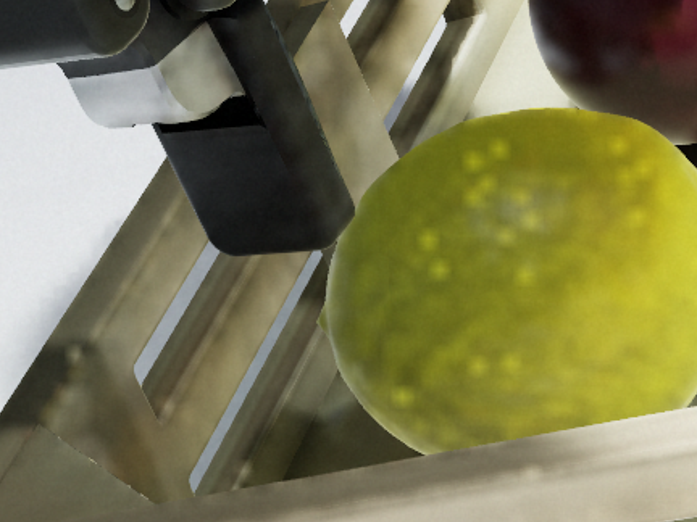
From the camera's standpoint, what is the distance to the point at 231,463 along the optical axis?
1.599 ft

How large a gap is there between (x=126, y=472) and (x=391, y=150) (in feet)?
0.367

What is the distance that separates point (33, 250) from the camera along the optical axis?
2.062 ft

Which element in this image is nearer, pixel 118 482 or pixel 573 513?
pixel 573 513

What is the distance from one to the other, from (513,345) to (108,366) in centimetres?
6.1

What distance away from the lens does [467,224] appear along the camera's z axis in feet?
1.419

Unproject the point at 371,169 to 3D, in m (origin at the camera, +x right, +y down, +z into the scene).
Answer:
(0.004, -0.016, 0.533)

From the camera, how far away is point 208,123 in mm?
417

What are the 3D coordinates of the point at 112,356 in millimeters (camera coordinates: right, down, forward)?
(-34, 14, 452)

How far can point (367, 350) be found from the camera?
17.41 inches

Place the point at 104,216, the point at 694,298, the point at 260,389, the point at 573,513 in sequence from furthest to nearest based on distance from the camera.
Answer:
the point at 104,216, the point at 260,389, the point at 694,298, the point at 573,513

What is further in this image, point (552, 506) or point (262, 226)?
point (262, 226)

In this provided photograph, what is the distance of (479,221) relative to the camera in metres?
0.432

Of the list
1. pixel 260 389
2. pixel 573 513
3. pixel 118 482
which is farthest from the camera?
pixel 260 389

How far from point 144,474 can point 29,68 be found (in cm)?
28.5

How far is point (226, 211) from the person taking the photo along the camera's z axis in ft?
1.369

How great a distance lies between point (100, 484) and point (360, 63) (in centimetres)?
16.4

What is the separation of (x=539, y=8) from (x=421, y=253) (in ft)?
0.347

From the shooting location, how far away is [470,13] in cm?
60.9

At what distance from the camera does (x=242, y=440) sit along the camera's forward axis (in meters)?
0.492

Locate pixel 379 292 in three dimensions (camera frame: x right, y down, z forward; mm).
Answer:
(4, 4, 438)

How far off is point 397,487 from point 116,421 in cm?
8.5

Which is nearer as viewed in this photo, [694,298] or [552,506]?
[552,506]
